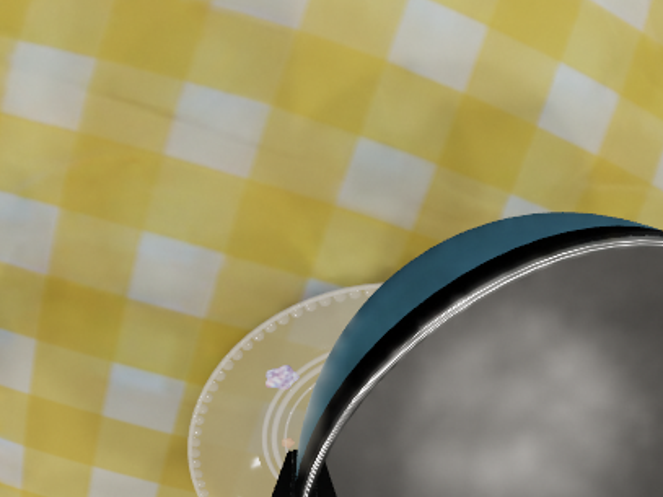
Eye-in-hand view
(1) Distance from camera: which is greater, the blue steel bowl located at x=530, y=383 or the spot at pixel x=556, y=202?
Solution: the spot at pixel x=556, y=202
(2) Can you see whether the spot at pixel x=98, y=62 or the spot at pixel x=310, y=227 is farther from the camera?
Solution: the spot at pixel x=310, y=227
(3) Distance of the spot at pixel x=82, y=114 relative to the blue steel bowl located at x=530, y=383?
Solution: 169 millimetres
